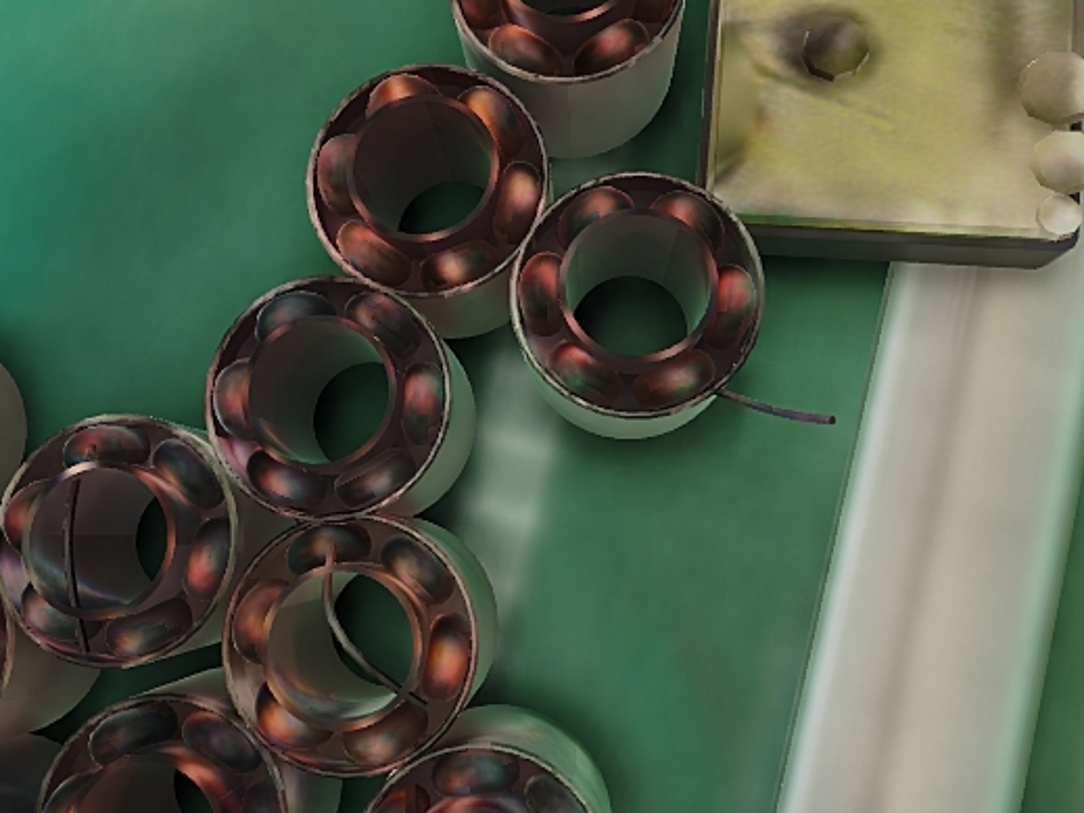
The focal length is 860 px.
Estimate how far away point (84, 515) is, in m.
0.164
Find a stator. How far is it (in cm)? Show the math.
Location: (381, 132)
Opposite edges: (390, 292), (470, 69)
Span in the image = √((470 − 390)² + (292 − 69)²) = 237 px
Physical span ≈ 4.4 cm
Depth = focal length × physical span / span in the image = 860 × 4.4 / 237 = 16.0 cm
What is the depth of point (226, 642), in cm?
15.0
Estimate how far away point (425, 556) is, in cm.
14.8
